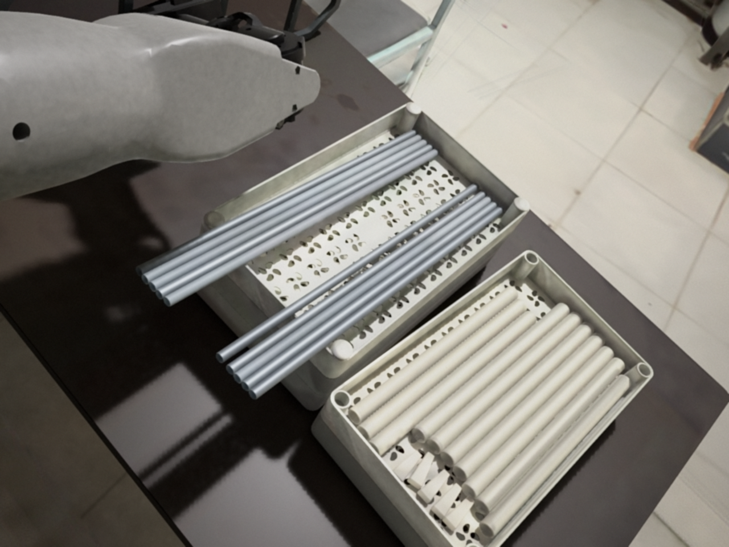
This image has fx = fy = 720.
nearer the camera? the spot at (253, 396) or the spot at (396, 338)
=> the spot at (253, 396)
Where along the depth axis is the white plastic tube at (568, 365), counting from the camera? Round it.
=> approximately 73 cm
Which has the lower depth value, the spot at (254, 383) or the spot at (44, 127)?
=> the spot at (44, 127)
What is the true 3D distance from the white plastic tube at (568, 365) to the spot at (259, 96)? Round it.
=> approximately 41 cm
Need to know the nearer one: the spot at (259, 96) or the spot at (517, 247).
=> the spot at (259, 96)
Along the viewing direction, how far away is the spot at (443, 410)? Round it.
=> approximately 66 cm
